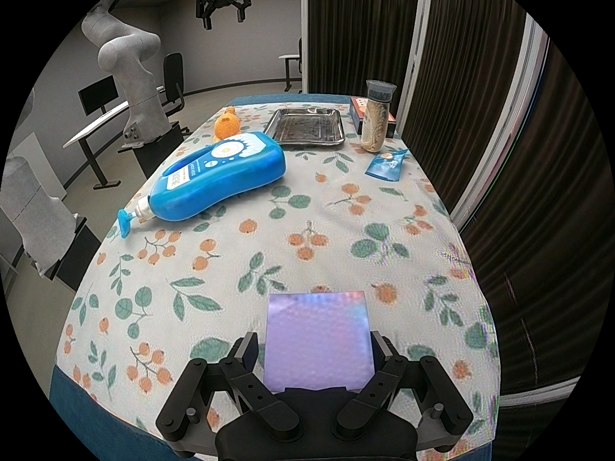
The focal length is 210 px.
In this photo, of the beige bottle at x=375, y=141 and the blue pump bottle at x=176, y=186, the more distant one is the beige bottle.
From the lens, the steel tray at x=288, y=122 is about 52.1 cm away.
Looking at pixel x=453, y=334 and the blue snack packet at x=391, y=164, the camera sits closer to pixel x=453, y=334.
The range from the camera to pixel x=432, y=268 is 22.5 cm.
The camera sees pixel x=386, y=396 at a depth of 7.0 cm.
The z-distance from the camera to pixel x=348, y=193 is 32.4 cm.
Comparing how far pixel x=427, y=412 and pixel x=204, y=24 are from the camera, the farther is pixel x=204, y=24.
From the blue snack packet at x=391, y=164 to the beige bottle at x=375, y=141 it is 6.8 cm.
